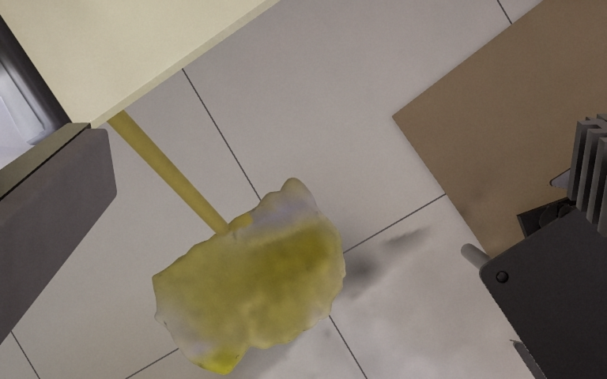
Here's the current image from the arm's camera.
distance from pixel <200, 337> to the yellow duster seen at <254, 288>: 49 millimeters
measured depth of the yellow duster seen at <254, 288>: 403 millimeters
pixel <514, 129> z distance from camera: 954 millimeters
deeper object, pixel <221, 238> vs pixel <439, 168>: Pixel <439, 168>
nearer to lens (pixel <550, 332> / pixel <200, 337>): Pixel <200, 337>
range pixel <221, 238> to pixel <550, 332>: 396 millimeters
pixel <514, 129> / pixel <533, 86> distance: 71 millimeters
